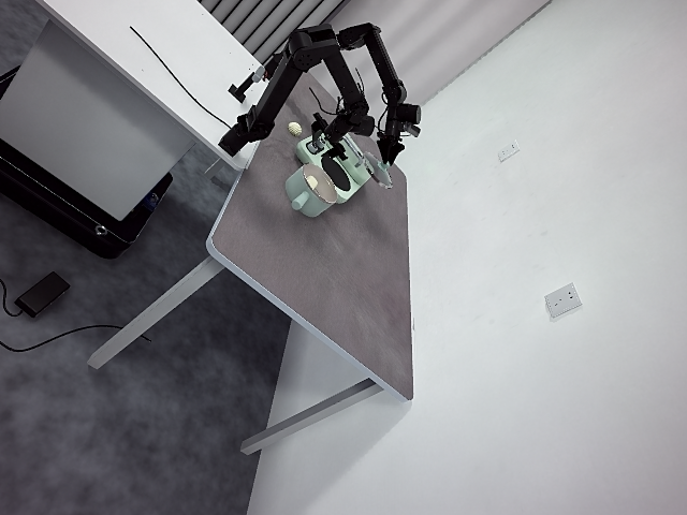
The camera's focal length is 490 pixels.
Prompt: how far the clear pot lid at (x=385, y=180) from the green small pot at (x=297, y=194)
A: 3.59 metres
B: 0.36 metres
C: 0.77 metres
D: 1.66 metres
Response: B

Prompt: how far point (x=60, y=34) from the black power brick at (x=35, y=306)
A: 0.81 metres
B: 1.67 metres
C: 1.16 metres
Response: A

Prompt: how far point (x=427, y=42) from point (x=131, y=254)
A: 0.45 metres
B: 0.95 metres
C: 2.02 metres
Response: C

